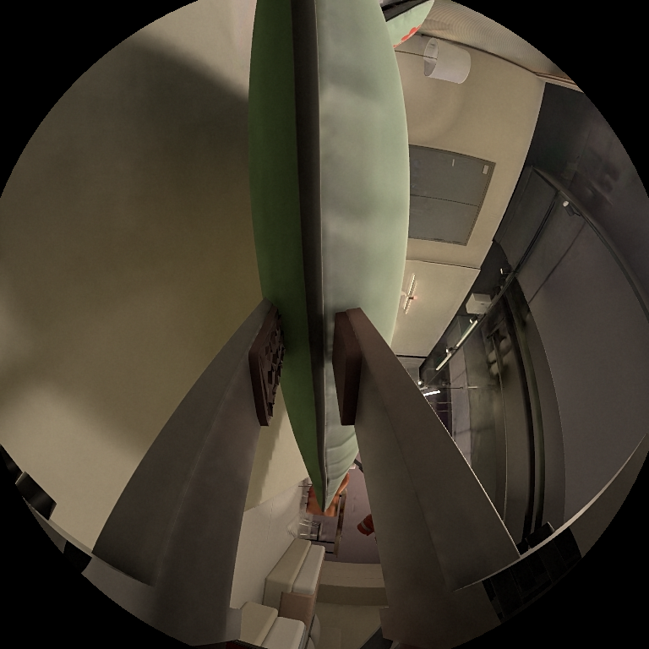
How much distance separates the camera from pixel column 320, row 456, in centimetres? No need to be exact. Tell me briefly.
Maybe 13 cm.
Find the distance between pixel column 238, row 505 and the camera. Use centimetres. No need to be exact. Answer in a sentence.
Pixel column 238, row 505 sits about 3 cm away.
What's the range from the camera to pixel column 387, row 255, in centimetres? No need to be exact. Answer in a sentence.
It's about 7 cm away.
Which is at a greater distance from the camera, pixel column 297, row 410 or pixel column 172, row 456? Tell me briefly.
Farther: pixel column 297, row 410
